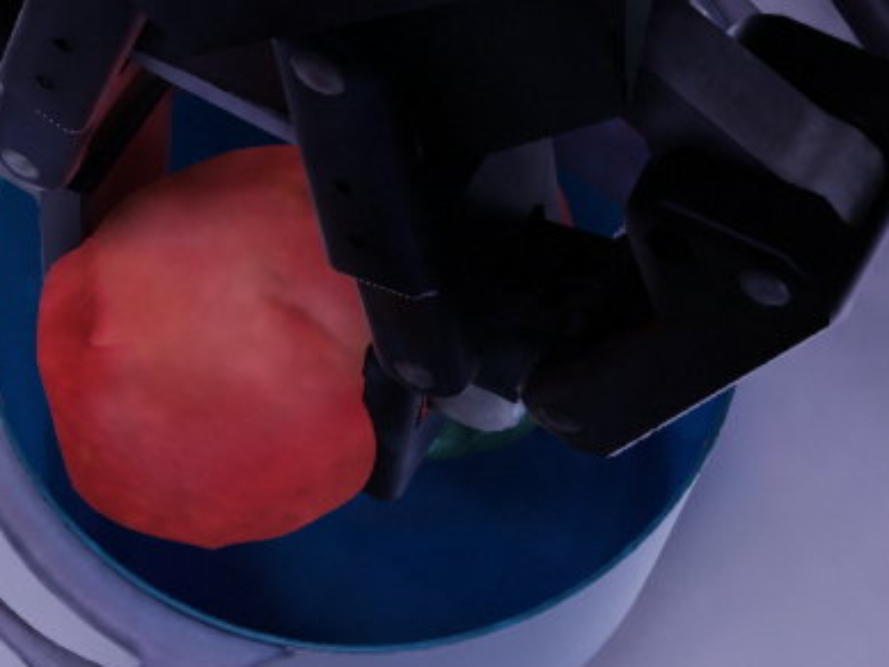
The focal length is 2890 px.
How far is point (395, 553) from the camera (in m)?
0.487
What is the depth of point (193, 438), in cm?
35.3
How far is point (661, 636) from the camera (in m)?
0.486
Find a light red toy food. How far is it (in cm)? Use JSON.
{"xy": [205, 422], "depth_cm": 35.1}
